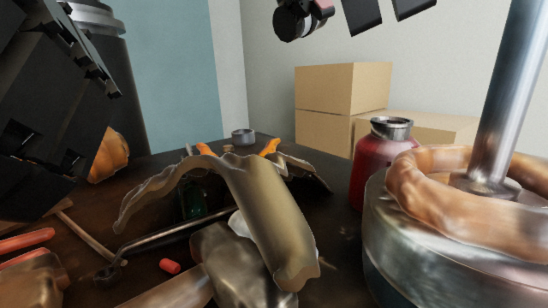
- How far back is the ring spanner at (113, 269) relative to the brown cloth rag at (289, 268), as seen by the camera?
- 4.7 cm
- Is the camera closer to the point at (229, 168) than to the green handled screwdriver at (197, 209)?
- Yes
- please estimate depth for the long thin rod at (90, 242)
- 20.4 cm
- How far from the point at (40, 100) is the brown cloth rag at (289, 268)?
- 15.1 cm
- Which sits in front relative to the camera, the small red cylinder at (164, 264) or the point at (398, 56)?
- The small red cylinder at (164, 264)
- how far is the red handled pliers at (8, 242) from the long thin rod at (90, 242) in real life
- 6.2 cm
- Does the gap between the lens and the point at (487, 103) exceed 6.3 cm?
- Yes
